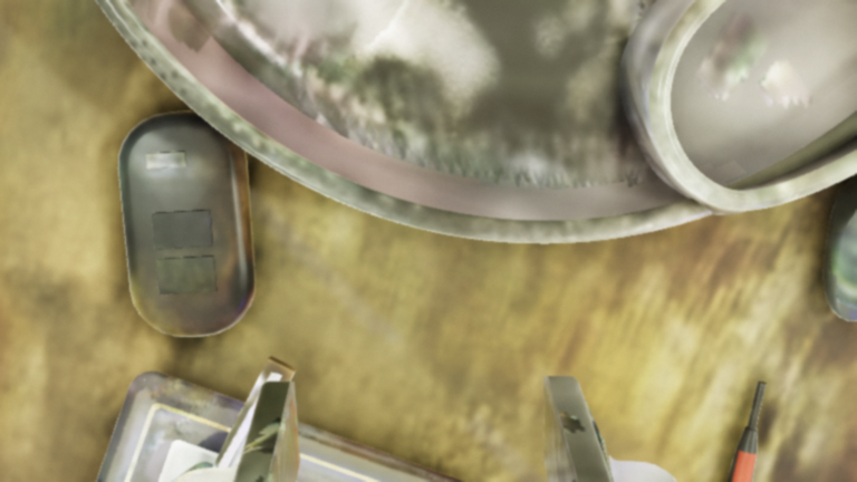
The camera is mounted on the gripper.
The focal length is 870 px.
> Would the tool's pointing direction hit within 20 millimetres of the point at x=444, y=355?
No.
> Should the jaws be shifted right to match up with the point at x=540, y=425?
Yes.
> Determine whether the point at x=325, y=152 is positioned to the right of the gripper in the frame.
No.
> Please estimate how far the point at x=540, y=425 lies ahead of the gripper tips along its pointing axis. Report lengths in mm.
85 millimetres.
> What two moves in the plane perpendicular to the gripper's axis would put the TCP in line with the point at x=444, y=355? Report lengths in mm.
Right 6 millimetres and down 41 millimetres.
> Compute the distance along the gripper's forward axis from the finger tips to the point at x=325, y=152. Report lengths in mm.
68 millimetres.
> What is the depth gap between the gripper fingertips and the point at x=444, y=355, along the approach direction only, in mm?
90 millimetres.
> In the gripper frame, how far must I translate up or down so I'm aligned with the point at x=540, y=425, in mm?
Down 65 millimetres.
